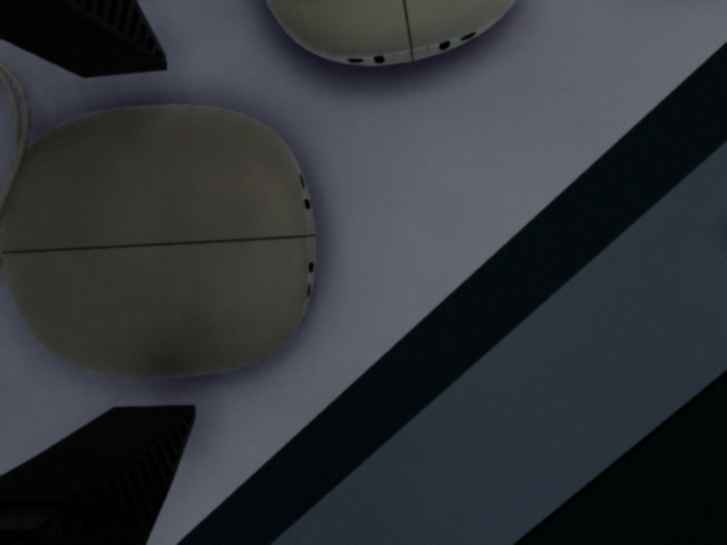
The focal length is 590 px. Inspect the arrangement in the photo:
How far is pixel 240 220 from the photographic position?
174 mm

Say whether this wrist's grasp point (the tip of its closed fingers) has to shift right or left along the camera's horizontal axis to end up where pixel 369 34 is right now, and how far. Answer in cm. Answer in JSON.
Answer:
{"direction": "right", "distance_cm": 6.8}

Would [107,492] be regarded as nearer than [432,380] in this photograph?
Yes

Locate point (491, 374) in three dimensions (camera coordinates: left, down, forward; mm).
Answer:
(-42, 34, 194)

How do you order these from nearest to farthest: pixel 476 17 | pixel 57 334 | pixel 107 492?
pixel 107 492 < pixel 476 17 < pixel 57 334

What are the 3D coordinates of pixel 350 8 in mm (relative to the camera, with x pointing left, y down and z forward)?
(4, -75, 167)

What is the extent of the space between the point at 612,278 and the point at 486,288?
0.040 metres

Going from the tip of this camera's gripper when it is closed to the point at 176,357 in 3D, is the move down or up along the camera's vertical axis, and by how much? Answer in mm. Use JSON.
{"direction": "down", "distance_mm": 38}

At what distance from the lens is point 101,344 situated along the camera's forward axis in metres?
0.187

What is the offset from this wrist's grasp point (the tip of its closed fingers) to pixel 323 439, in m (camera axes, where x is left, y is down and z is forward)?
(-0.052, 0.070, 0.001)

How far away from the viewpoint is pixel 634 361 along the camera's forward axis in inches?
7.43

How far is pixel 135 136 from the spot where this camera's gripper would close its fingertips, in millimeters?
40

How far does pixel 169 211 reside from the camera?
0.176 metres

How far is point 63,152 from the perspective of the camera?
0.183 metres

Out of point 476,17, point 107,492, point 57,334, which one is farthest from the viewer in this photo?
point 57,334

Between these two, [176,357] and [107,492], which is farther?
[176,357]

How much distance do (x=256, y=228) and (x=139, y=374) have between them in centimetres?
6.4

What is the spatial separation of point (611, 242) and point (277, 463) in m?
0.136

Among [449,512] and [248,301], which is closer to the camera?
[248,301]

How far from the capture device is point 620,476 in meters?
0.193

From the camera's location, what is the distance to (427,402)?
201mm

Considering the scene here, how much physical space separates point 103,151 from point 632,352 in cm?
17.8

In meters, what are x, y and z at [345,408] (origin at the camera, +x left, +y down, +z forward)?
(0.006, 0.047, 0.205)

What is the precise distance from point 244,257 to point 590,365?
115 mm

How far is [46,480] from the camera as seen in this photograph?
0.132 meters

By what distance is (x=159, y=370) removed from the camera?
0.189m

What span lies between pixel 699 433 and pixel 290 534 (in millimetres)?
141
